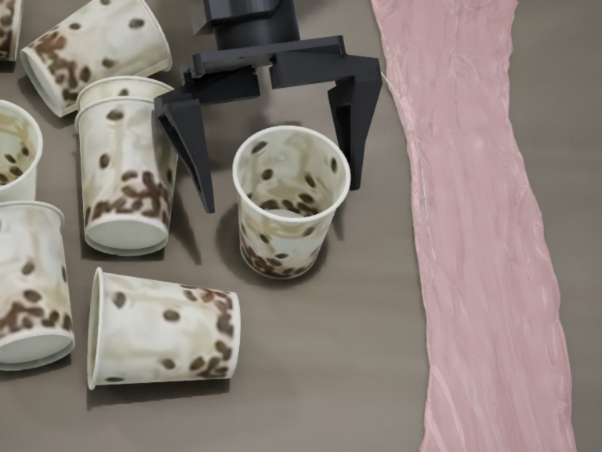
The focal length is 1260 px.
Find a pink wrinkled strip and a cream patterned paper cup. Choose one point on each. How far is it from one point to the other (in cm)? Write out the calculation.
Pink wrinkled strip: pixel (509, 359), depth: about 86.3 cm
Cream patterned paper cup: pixel (276, 224), depth: about 81.9 cm
Offset in the image plane: about 18.4 cm
Depth offset = 86.3 - 81.9 = 4.4 cm
Total distance = sqrt(offset in the image plane^2 + depth offset^2) = sqrt(18.4^2 + 4.4^2) = 18.9 cm
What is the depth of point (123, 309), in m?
0.780
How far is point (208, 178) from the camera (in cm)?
81.8
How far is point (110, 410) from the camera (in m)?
0.819
